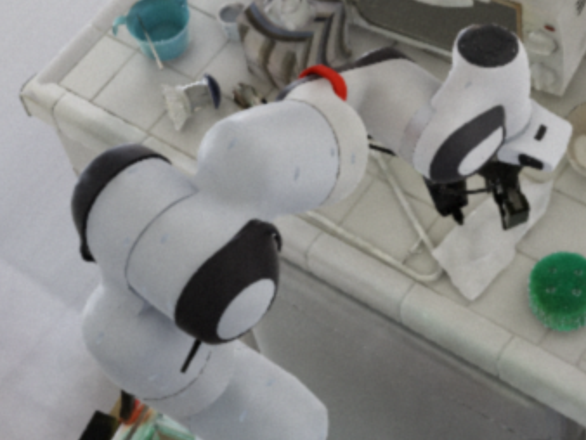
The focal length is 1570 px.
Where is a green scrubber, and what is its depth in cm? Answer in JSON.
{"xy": [567, 297], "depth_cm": 207.3}
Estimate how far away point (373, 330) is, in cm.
220.7
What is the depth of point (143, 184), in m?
1.422
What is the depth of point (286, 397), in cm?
165.6
